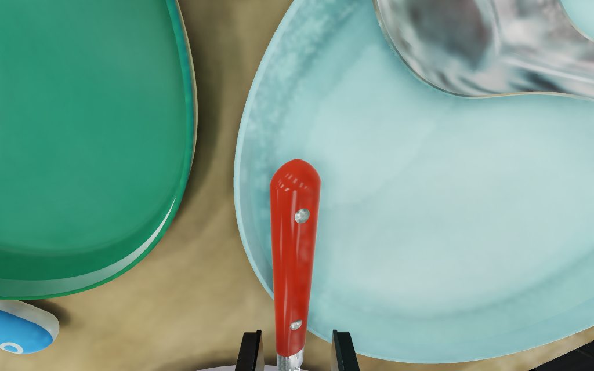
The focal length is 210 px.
The range from the camera to pixel (x=507, y=290) is 116 mm.
The separation between the fingertips and pixel (x=529, y=138) measures 127 mm.
Aligning the TCP with pixel (x=495, y=59) requires a shift to the right.
The gripper is lined up with pixel (x=507, y=290) once it moves 117 mm right and 2 mm up.
